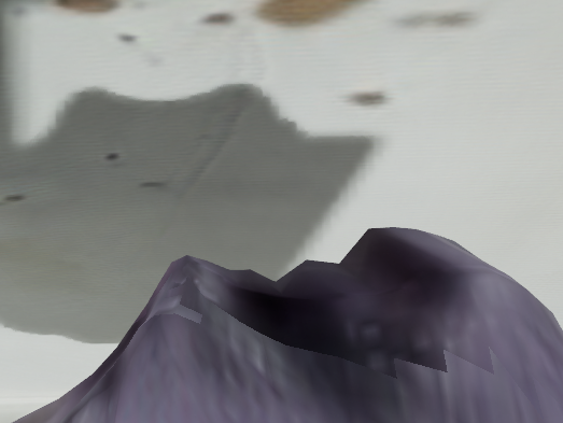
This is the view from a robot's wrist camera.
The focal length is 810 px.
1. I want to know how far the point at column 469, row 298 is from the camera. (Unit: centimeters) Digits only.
6.9
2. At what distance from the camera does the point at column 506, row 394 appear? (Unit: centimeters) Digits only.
6.3
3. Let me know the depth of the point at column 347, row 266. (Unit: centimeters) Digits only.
8.3
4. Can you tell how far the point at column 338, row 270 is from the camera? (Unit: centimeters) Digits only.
8.1
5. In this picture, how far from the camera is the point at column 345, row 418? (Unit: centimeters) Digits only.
6.3
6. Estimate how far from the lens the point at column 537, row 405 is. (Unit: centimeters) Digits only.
6.3
